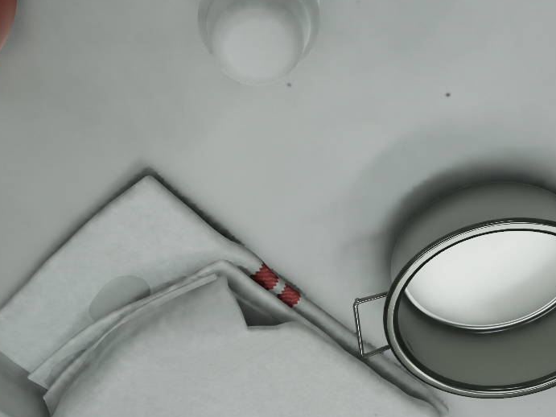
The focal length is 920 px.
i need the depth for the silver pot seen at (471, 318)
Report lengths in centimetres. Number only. 43.5
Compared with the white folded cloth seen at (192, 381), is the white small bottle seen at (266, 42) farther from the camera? no
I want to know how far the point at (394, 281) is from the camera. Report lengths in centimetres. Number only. 37.5
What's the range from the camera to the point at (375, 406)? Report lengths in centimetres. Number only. 44.6
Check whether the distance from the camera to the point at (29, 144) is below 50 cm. yes
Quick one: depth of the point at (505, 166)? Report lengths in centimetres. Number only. 38.7
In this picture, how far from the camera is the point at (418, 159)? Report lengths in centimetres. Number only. 38.6
